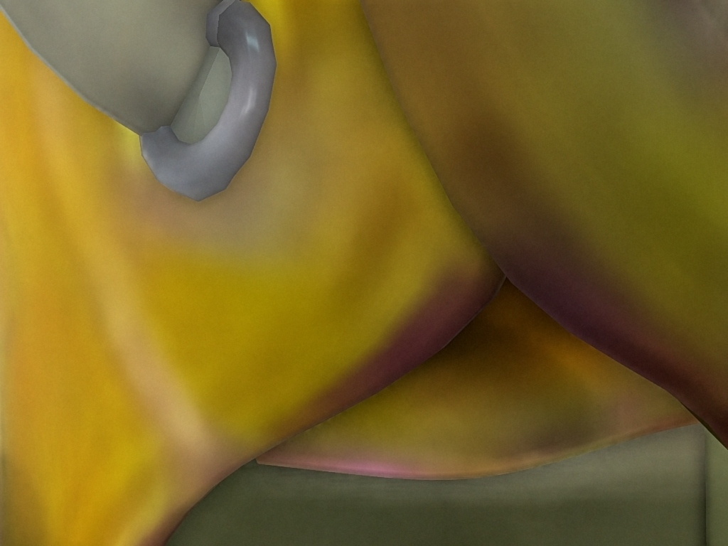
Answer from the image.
[request] Let me know the depth of the point at (593, 470).
A) 71 millimeters
B) 131 millimeters
[reply] A) 71 millimeters
[request] Depth-wise, which is further back, the point at (60, 247) or the point at (424, 539)?
A) the point at (424, 539)
B) the point at (60, 247)
[reply] A) the point at (424, 539)
[request] The point at (655, 332) — depth in mm?
[reply] 21 millimeters
[request] camera to the point at (1, 202) longer than camera to the point at (339, 225)?
A) Yes
B) No
[reply] A) Yes
[request] Tell me how far into the scene the point at (402, 506) sits, measured from the camera.
A) 46 millimeters
B) 163 millimeters
C) 107 millimeters
D) 71 millimeters
[reply] D) 71 millimeters
